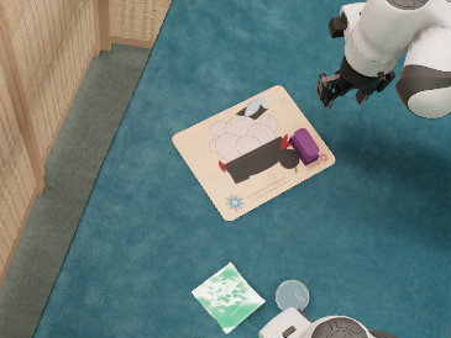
The physical width of the green sachet comes out to 0.3 feet.
The 3D distance between the purple block at pixel (305, 141) and the green sachet at pixel (234, 295) comes to 1.1 feet.
The distance between the lens and the green sachet is 4.2 feet.
